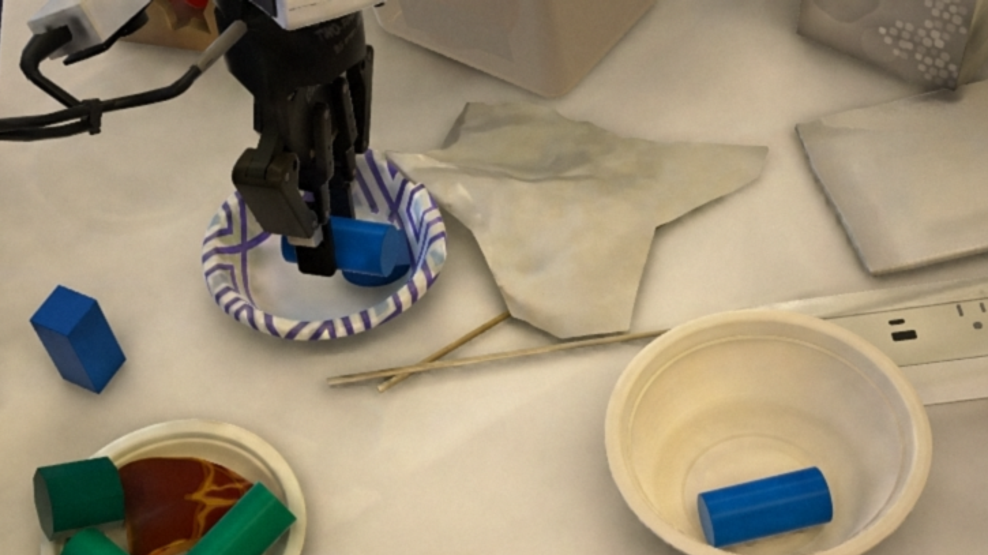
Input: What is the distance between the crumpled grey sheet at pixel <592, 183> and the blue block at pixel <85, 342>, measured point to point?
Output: 32.2 cm
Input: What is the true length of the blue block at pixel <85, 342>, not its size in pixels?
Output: 6.6 cm
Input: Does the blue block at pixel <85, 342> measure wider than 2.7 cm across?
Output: yes
